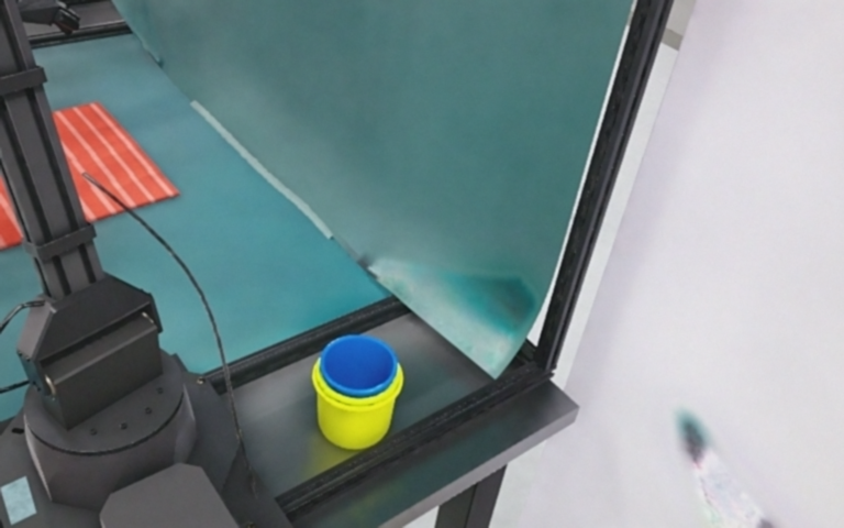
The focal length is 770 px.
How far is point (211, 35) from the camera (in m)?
1.19
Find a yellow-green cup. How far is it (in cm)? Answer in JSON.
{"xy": [364, 430], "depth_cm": 72.9}
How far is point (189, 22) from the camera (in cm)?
122.7
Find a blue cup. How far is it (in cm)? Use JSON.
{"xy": [340, 360], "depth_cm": 75.6}
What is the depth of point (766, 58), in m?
0.58
